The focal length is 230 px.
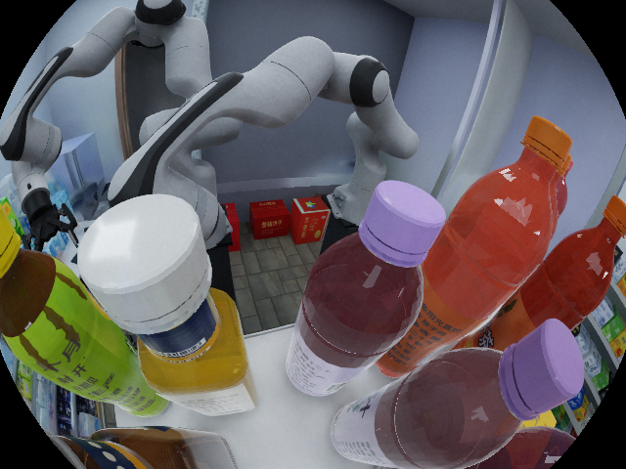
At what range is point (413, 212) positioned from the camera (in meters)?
0.072

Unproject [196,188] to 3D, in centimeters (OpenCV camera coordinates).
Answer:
(-16.7, -6.6, 29.5)

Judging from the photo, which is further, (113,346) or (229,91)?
(229,91)

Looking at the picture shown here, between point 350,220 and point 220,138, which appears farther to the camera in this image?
point 350,220

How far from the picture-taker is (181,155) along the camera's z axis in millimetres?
429

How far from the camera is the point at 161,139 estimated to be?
213 millimetres

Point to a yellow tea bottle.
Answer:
(205, 341)

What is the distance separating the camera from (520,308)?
0.138 metres

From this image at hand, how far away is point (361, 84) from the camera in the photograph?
33.1 centimetres

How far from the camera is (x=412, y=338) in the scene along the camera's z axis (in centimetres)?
16.5

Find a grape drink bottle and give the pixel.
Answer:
(466, 418)

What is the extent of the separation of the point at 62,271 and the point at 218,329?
8.9cm

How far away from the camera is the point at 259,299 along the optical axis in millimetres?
1944

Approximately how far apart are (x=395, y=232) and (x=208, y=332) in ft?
0.257

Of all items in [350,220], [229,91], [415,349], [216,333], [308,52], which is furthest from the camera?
[350,220]

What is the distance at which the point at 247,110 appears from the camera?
0.267 m

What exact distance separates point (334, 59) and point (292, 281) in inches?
79.32

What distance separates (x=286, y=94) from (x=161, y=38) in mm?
417

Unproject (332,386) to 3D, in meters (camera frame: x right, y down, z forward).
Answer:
(0.014, 0.115, 0.148)
